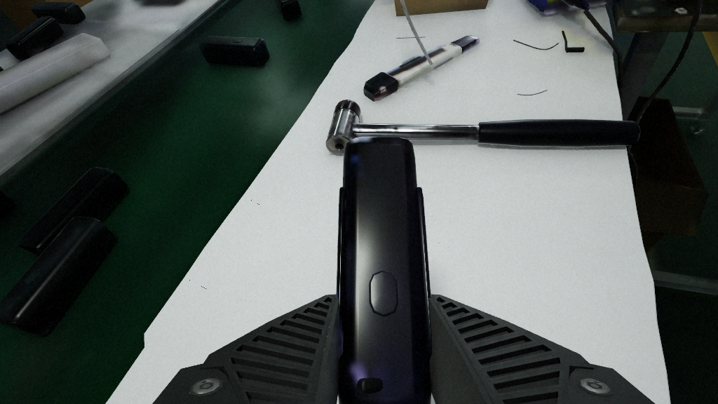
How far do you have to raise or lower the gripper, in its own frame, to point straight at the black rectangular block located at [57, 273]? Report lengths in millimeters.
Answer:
27mm down.
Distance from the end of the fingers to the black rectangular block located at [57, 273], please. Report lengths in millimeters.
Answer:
Roughly 302mm.
